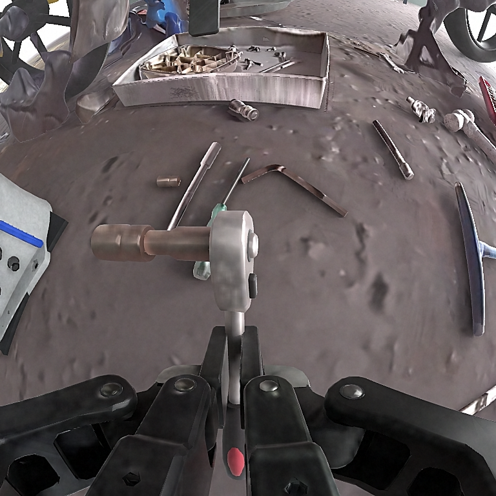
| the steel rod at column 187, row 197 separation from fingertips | 18.2 centimetres |
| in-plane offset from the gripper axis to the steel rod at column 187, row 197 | 5.7 centimetres to the left, 7.5 centimetres up |
